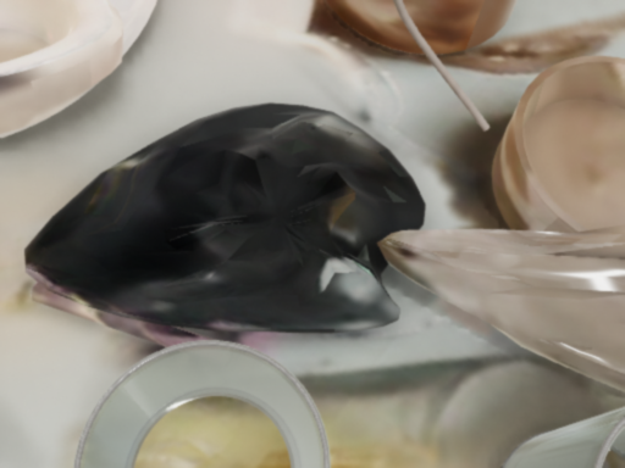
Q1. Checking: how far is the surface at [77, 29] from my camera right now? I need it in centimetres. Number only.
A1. 20

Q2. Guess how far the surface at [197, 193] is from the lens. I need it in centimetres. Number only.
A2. 22

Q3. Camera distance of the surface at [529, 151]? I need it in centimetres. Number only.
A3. 25

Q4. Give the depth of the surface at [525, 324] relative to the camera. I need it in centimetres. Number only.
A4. 20

